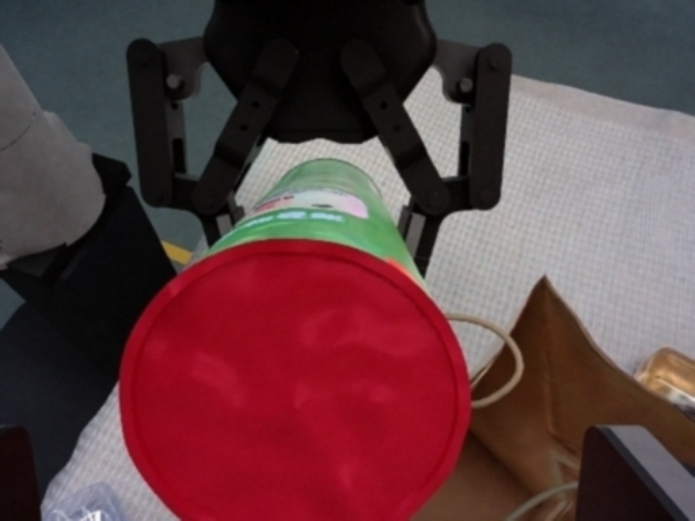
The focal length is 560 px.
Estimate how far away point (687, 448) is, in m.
0.290
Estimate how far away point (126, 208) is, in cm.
70.1
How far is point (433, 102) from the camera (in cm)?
77.5
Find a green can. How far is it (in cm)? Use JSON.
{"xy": [291, 421], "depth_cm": 10.5}
